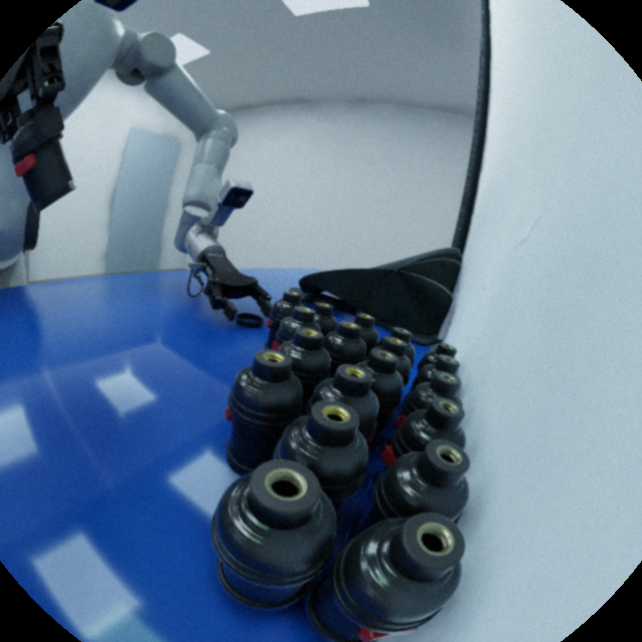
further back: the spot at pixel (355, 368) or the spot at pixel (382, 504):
spot at pixel (355, 368)
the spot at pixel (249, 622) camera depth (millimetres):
59
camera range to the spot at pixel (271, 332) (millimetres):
296
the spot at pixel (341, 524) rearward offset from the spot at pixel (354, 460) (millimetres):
27
